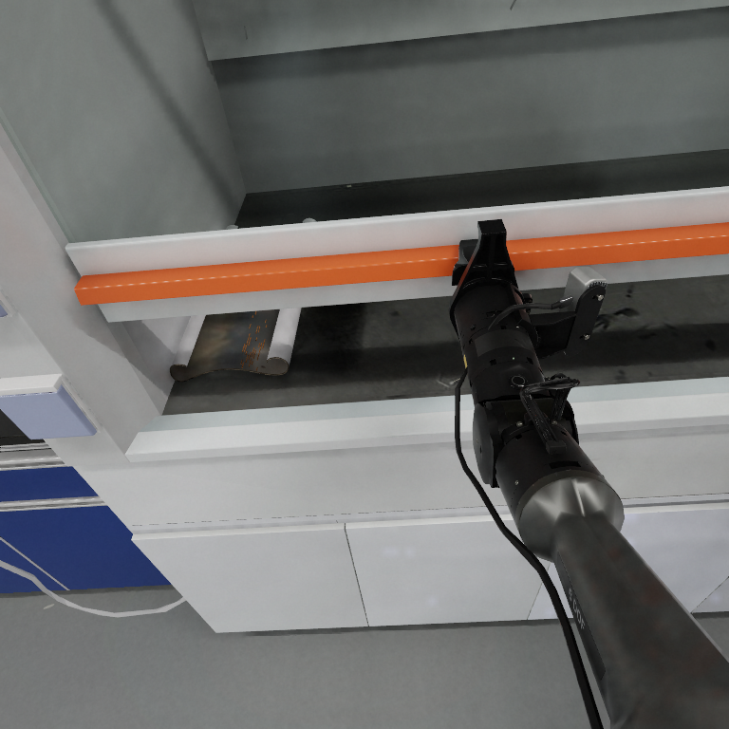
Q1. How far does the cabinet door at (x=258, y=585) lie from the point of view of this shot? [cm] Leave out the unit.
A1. 100.3

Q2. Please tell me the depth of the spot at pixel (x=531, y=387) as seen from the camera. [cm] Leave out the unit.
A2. 30.8

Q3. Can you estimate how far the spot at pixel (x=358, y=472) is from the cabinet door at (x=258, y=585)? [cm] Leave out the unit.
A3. 44.2

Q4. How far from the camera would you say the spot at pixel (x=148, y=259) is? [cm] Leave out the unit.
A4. 52.2

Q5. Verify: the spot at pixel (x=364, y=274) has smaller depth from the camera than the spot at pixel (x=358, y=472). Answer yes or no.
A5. Yes

